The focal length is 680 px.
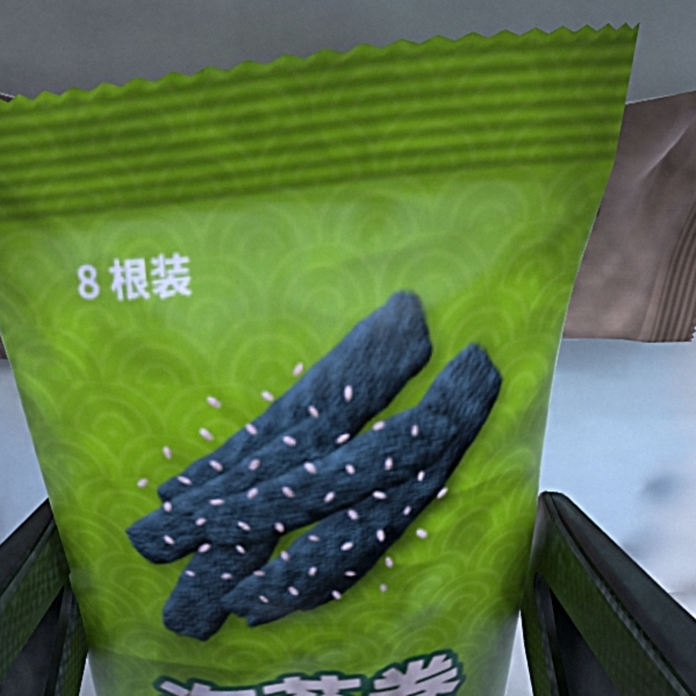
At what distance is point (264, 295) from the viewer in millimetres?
80

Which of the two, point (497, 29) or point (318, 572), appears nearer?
point (318, 572)

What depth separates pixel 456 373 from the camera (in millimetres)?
85

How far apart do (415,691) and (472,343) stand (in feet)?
0.190

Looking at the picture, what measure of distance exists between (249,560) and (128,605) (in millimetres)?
21

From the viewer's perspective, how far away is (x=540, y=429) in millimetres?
96

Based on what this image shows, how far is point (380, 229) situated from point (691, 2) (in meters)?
0.124

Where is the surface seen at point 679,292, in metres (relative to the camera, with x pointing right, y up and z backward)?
(0.077, 0.013, -0.167)

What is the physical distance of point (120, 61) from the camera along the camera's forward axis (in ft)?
0.486

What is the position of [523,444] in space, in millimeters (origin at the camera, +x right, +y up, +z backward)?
(23, -13, -94)

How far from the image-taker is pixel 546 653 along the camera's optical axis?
103mm

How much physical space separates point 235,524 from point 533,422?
0.042 metres

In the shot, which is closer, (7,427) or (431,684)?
(431,684)

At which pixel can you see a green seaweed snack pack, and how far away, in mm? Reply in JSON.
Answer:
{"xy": [199, 409], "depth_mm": 81}

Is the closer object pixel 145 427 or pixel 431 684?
pixel 145 427

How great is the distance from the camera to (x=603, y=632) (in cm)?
8.6

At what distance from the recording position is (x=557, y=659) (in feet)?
0.341

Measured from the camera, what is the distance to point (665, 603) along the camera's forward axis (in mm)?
86
